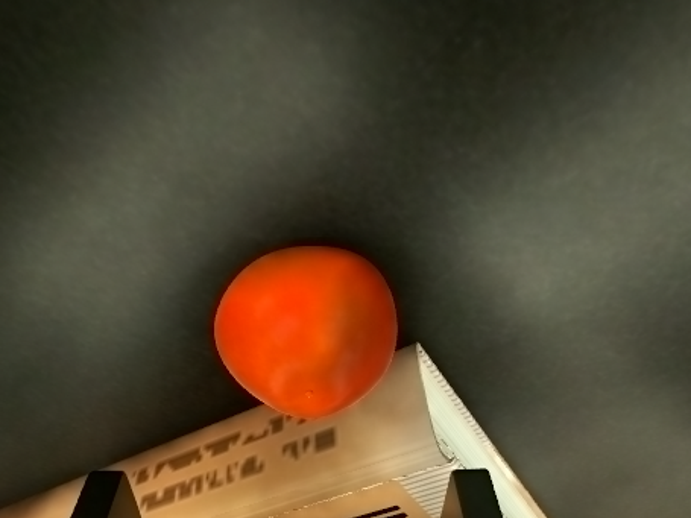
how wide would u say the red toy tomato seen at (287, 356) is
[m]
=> 0.045 m
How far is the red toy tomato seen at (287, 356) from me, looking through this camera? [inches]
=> 5.2 in
